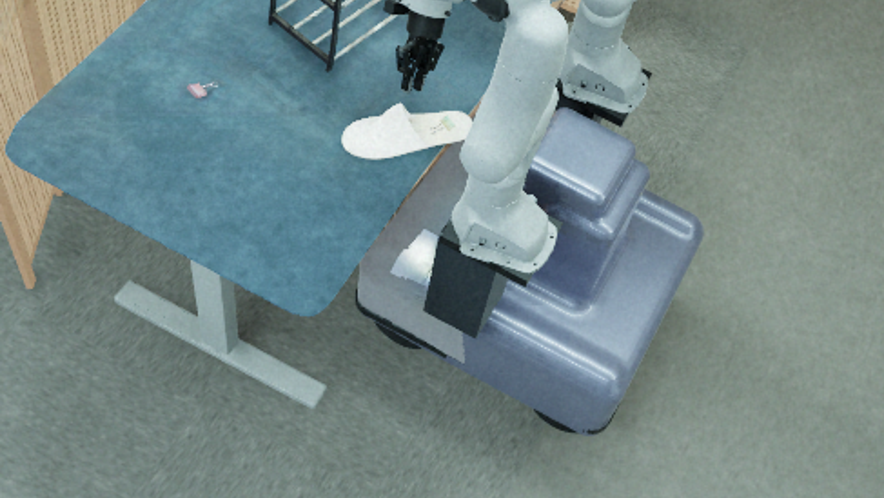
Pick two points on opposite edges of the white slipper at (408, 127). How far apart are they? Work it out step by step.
Real size ~ 28.0 cm
Edge pixels: (343, 143), (464, 114)
Size in pixels = sqrt((464 - 343)**2 + (143 - 114)**2) = 124 px
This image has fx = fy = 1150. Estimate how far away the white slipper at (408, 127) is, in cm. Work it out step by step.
Depth = focal length * real size / size in pixels = 1150 * 28.0 / 124 = 259.7 cm
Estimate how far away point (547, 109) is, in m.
2.135
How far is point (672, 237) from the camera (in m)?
2.967
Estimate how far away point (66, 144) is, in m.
2.315
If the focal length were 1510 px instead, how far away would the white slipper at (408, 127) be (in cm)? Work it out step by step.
Depth = focal length * real size / size in pixels = 1510 * 28.0 / 124 = 341.0 cm
